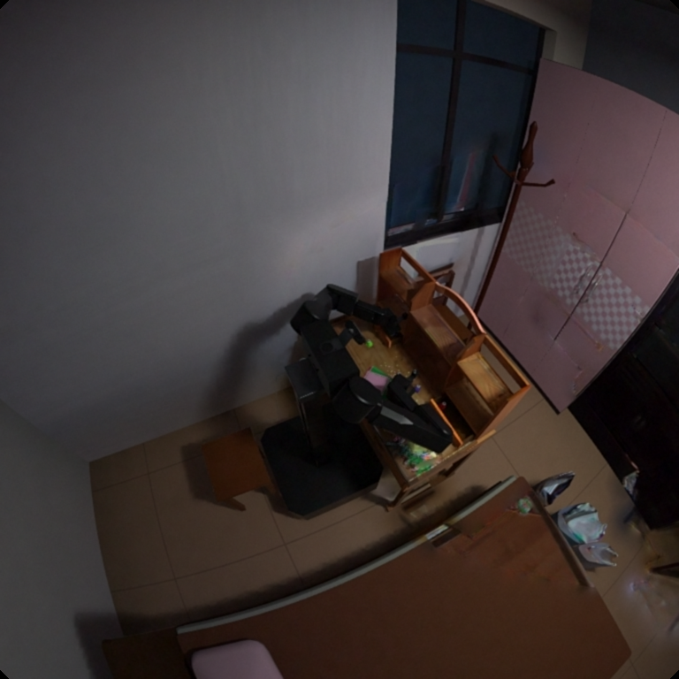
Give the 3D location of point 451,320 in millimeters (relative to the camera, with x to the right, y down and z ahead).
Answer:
(817, -139, 2289)

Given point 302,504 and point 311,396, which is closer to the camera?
point 311,396

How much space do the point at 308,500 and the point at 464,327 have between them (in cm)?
157.0

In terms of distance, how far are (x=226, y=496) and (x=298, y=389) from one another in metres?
0.876

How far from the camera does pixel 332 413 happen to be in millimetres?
2044

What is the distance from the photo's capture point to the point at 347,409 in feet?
3.301

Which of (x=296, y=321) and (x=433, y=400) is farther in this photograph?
(x=433, y=400)

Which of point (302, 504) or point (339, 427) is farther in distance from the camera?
point (339, 427)

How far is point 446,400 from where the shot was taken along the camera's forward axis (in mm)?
1521

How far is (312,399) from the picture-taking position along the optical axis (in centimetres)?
117.0

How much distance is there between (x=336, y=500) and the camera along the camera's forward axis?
1.690 meters

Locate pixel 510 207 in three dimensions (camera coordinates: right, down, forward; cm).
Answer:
(101.4, -78.3, 164.5)

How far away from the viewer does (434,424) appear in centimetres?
111.5

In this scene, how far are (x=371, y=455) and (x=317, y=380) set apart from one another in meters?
0.916

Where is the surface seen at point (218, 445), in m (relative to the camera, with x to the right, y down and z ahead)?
(-0.688, 0.603, 1.711)

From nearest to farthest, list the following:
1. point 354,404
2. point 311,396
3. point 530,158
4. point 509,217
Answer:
point 354,404 → point 311,396 → point 530,158 → point 509,217

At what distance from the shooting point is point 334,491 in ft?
5.664

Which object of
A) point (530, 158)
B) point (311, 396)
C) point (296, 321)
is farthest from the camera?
point (530, 158)

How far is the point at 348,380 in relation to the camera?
40.50 inches

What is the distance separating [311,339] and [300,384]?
0.167 meters

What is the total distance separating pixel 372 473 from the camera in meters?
1.789

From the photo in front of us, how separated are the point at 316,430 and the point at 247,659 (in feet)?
3.756

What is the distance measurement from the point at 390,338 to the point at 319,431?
0.655 m
